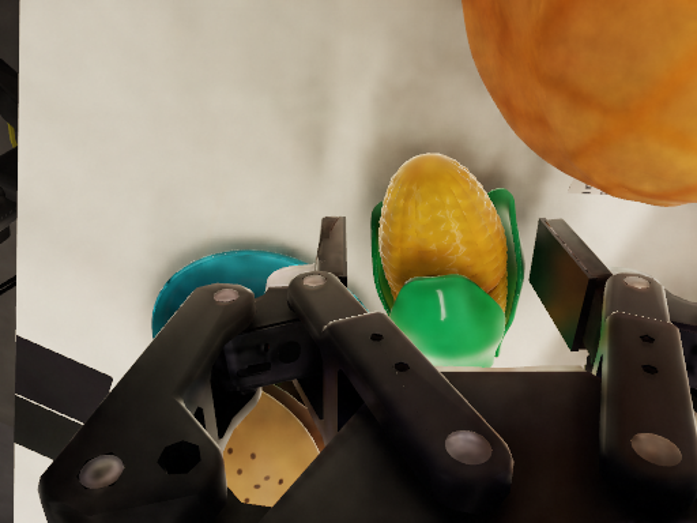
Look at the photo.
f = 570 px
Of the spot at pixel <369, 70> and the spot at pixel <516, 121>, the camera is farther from the spot at pixel <369, 70>.
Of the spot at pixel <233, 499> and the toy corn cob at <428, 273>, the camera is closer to the spot at pixel <233, 499>.
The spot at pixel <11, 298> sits 147.0 cm from the camera.
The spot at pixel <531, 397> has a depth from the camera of 9.6 cm.
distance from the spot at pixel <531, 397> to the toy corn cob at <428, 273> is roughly 6.4 cm
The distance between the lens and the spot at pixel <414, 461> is 7.8 cm.
